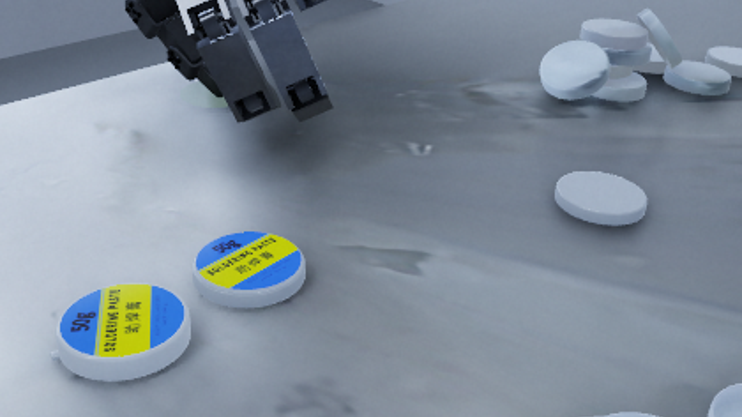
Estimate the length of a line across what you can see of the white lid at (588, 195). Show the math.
Actual size: about 5.2 cm
Opposite edges: (554, 189), (646, 207)
Size in the image = sqrt((646 - 554)^2 + (207 - 189)^2) = 94 px
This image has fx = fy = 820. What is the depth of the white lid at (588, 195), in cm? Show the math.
Depth = focal length * actual size / size in the image = 820 * 5.2 / 94 = 45.4 cm
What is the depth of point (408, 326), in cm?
35.9
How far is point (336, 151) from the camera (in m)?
0.505
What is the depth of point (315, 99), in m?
0.480
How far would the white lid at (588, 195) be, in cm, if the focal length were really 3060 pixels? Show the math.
Depth = focal length * actual size / size in the image = 3060 * 5.2 / 94 = 169.3 cm
